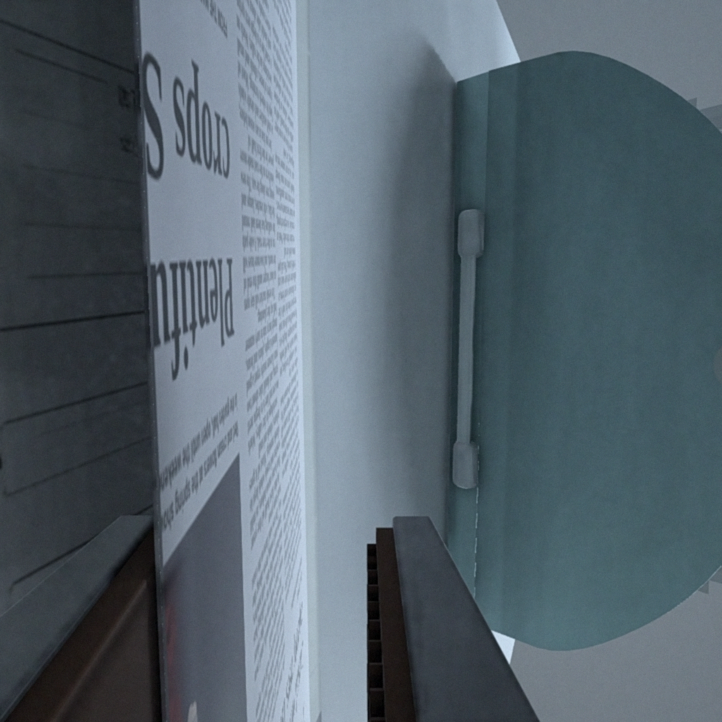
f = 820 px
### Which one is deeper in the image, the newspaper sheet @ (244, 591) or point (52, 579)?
newspaper sheet @ (244, 591)

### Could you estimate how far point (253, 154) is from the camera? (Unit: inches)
5.7

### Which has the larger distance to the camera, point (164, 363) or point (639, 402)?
point (639, 402)

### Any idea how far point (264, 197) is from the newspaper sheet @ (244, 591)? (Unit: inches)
2.9

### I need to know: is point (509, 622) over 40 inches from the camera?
Nope

